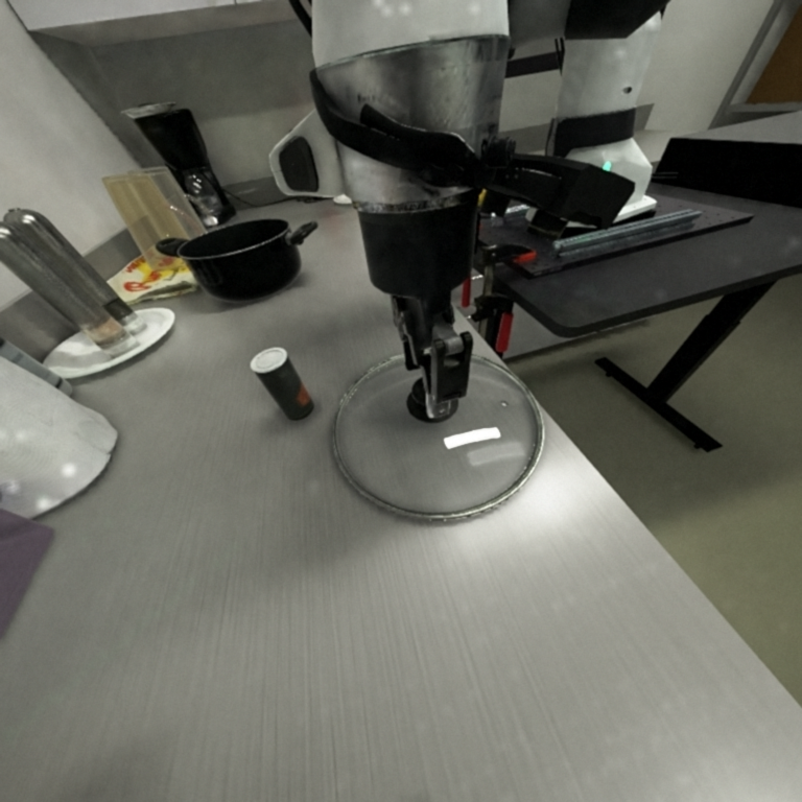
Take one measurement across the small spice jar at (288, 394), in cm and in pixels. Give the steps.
Real span ≈ 3.8 cm
Edges: (275, 402), (304, 386)
Apparent span = √((304 - 275)² + (402 - 386)²) = 33 px
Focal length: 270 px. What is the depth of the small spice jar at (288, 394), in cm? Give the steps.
Depth = focal length × real span / apparent span = 270 × 3.8 / 33 = 31.1 cm
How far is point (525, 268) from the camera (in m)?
0.458
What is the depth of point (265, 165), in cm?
121.7
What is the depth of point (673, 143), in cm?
67.2
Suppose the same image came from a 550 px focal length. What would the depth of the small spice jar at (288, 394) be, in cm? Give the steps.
Depth = focal length × real span / apparent span = 550 × 3.8 / 33 = 63.3 cm
